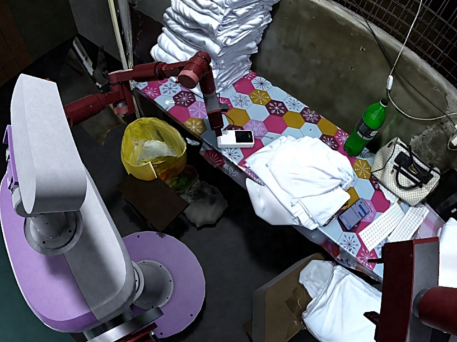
Edge to edge, the bunched white cloth near 291,169 spans 0.25 metres.
Of the folded white cloth near 329,324 and the yellow container near 149,155, nearest the camera position is the folded white cloth.
In camera coordinates, the white power bank near 237,140 has a depth of 0.95 metres.
